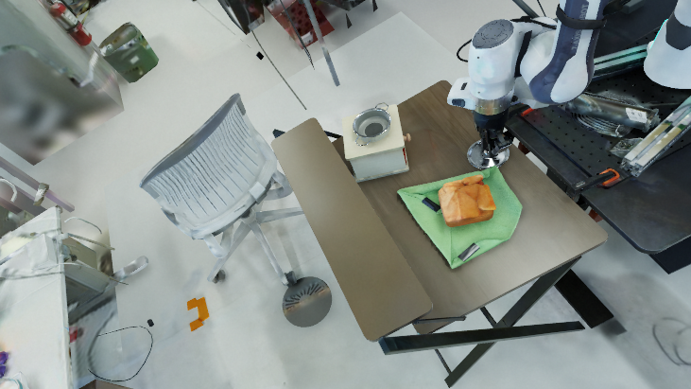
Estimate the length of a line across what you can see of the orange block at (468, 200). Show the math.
Actual span ≈ 11.3 cm
Endpoints: (441, 209), (491, 194)
Span in the image = √((491 − 441)² + (209 − 194)²) = 52 px
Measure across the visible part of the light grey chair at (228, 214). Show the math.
Actual span ≈ 41.0 cm
Endpoints: (195, 239), (283, 175)
Span in the image = √((283 − 195)² + (239 − 175)²) = 109 px
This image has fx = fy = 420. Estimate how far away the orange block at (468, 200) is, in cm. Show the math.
Depth = focal length × actual span ÷ span in the image = 420 × 11.3 ÷ 52 = 91.3 cm
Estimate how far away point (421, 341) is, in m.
0.86
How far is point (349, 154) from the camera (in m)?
1.08
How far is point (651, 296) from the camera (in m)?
1.39
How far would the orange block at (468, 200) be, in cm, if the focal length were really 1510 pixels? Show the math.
Depth = focal length × actual span ÷ span in the image = 1510 × 11.3 ÷ 52 = 328.1 cm
